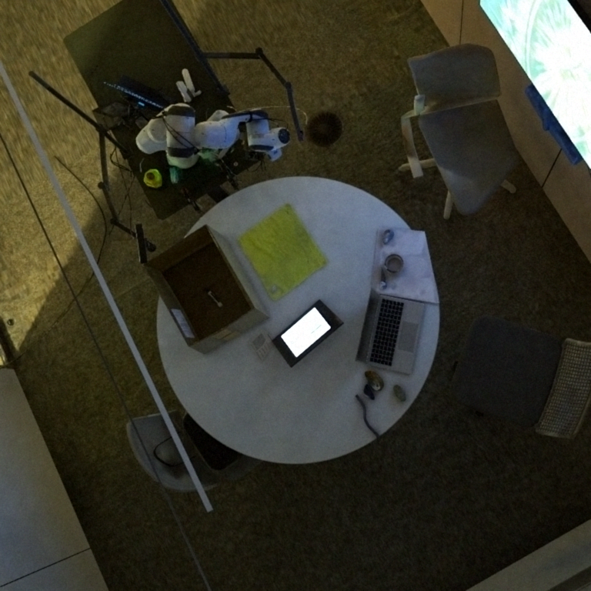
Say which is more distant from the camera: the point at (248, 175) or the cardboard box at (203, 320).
The point at (248, 175).
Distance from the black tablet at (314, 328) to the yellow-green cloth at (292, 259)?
1.2 ft.
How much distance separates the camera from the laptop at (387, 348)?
10.8 ft.
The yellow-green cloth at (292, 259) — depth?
11.3 ft.
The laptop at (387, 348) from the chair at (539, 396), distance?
2.6 ft.
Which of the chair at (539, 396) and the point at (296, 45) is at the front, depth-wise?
The chair at (539, 396).
